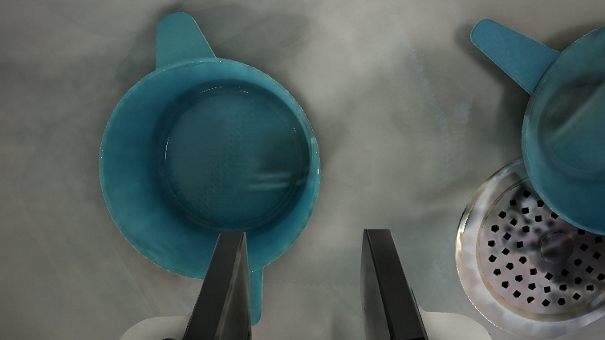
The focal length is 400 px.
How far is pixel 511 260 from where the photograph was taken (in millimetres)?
232

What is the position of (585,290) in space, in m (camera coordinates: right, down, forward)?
(0.163, 0.070, 0.233)

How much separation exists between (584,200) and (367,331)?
174mm

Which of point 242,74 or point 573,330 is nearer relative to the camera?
point 242,74

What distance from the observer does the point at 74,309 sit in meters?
0.186

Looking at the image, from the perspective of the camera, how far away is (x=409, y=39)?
212 mm

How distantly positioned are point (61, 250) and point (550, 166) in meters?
0.253

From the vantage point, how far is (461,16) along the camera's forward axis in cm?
21.0

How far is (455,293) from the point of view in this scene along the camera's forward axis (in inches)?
9.09

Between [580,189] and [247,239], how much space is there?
177mm

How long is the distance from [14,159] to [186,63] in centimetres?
9.2

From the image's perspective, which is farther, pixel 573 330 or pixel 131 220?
pixel 573 330

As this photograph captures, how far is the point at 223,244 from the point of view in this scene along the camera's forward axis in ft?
0.313

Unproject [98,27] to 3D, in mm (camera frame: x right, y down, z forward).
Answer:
(-79, -55, 156)

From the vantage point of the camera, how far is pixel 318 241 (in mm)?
228

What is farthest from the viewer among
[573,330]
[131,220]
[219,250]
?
[573,330]

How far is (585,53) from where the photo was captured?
19.0 centimetres
